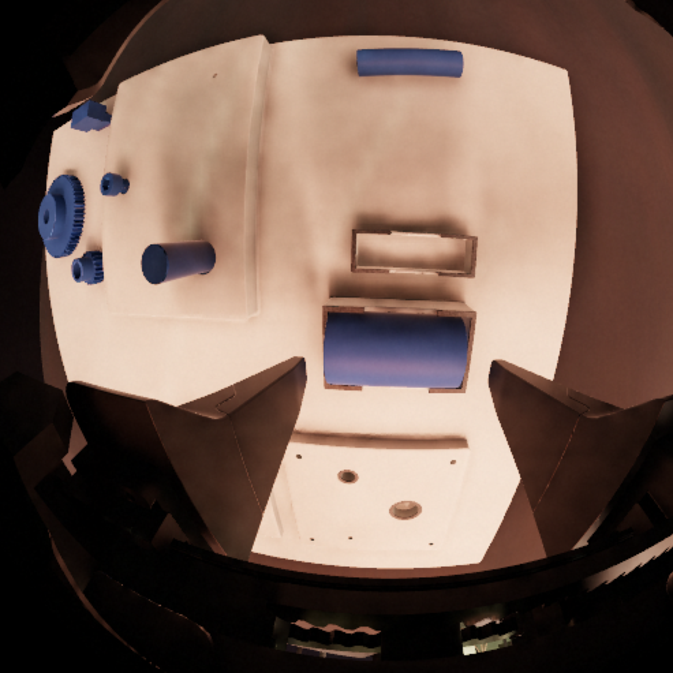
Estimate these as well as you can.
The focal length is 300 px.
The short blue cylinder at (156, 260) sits 0.101m from the camera.
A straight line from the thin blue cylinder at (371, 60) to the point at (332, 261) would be 0.099m long.
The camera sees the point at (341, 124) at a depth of 0.118m.
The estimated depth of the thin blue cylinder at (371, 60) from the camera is 0.094m.
